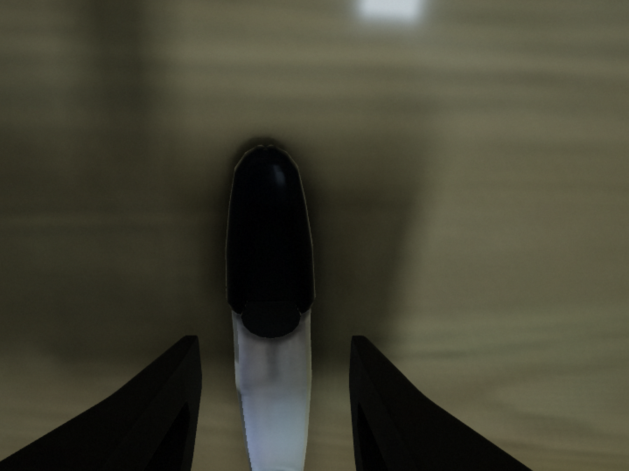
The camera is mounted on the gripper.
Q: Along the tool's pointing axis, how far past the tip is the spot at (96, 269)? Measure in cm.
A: 1.0 centimeters
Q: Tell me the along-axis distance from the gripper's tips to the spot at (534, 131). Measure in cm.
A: 0.6 centimeters
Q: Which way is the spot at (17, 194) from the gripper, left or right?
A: left
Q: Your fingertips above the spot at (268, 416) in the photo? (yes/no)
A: yes
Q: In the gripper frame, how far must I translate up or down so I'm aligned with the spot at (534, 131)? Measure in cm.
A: up: 5.1 centimeters
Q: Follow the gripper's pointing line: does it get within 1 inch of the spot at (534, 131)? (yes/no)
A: no
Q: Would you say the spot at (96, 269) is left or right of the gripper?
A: left
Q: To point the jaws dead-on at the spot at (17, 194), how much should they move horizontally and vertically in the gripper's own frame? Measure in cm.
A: left: 5.4 centimeters / up: 3.7 centimeters
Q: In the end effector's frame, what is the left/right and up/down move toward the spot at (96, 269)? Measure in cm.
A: left: 4.2 centimeters / up: 1.7 centimeters
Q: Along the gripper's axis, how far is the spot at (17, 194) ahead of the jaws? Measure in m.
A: 0.008 meters
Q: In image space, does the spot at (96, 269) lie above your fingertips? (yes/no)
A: yes
